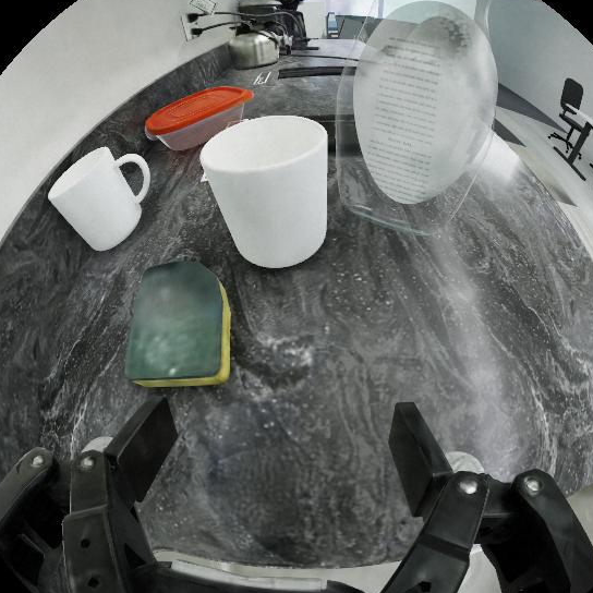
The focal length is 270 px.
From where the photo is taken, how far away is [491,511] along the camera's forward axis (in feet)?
0.12

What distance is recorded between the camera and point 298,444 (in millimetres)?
138

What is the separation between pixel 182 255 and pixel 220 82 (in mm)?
680

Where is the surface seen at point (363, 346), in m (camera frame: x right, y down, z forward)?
(0.042, 0.031, 0.165)

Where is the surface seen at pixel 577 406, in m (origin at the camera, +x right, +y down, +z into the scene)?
(0.220, 0.081, 0.115)

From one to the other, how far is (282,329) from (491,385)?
0.15 meters

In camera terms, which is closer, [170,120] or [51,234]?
[51,234]

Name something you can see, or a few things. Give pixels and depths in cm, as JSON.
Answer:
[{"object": "clear plastic bottle", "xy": [438, 112], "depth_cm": 10.8}, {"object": "white mug", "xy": [281, 185], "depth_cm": 13.4}, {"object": "yellow green sponge", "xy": [164, 345], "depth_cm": 15.7}, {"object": "food container", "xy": [189, 140], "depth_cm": 31.8}]

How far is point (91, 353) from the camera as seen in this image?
0.599 ft

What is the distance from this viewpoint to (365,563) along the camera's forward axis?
0.312 feet

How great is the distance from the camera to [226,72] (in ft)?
2.17

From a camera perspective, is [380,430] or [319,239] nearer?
[380,430]

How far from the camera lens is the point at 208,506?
12.1cm

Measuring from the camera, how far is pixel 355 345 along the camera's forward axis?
0.17 metres

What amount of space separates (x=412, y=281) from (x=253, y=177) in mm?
132

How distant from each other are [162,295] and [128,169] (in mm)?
281

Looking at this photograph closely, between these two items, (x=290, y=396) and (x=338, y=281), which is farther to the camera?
(x=338, y=281)

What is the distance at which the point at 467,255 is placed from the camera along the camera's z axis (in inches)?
7.65
